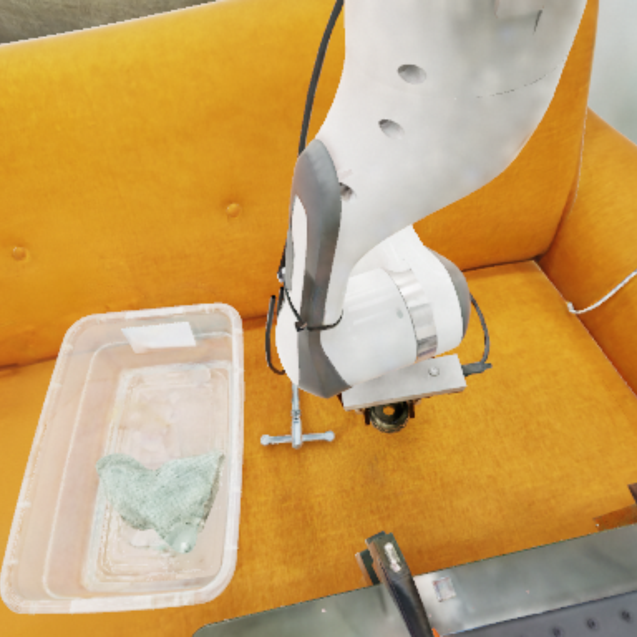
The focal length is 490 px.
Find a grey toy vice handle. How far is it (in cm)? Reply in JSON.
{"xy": [296, 433], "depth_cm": 76.1}
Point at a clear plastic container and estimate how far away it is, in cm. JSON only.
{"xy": [179, 360], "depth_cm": 84.2}
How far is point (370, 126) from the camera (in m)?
0.251
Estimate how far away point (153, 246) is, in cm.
78.7
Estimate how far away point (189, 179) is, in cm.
74.2
